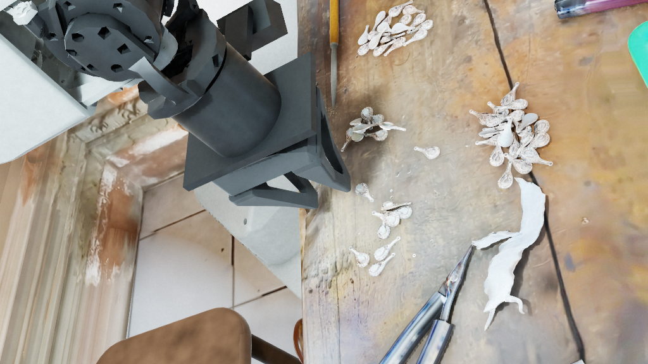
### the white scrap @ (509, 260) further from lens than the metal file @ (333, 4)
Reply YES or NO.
NO

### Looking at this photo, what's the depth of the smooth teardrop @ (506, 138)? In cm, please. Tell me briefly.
Roughly 55.3 centimetres.

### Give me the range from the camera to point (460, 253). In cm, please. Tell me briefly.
Depth: 53.1 centimetres.

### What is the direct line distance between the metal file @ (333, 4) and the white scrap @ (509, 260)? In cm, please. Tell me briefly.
approx 34.9 centimetres

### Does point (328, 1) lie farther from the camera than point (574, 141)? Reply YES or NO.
YES

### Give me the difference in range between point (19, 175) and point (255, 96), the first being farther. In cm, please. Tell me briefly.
Just about 139.7 centimetres.

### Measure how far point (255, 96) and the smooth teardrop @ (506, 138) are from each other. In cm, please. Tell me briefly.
Around 18.4 centimetres, point to point.

